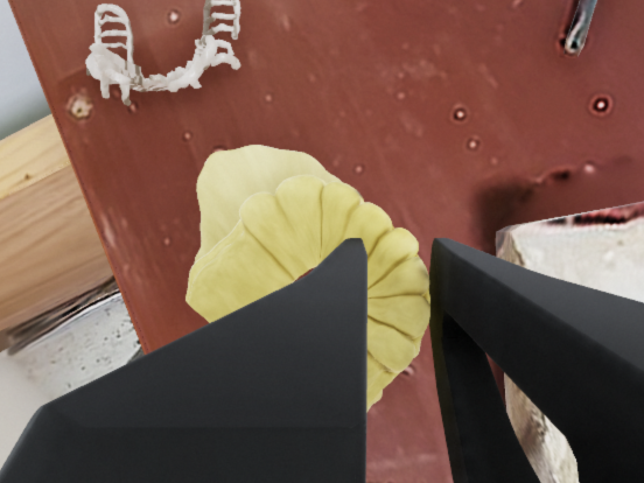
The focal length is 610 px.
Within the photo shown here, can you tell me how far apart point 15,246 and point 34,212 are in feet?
0.10

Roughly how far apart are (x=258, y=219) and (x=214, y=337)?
5.8 cm

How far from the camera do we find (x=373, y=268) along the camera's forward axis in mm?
109

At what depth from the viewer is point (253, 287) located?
0.12m

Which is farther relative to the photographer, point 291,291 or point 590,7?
point 590,7

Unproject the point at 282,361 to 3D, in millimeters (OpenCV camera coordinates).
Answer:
(-3, 8, 42)

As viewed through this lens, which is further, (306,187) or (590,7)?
(590,7)

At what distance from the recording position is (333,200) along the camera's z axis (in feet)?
0.34

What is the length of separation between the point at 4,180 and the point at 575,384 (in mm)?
219

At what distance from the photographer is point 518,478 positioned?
3.21 inches

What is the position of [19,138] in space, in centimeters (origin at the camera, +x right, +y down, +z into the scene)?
(-10.9, -3.7, 22.0)

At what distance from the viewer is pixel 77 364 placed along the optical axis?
34.6 cm

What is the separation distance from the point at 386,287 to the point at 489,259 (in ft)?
0.09

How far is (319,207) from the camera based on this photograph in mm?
106

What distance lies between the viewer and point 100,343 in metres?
0.35

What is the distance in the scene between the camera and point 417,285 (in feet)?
0.32

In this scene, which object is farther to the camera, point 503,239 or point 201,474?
point 503,239
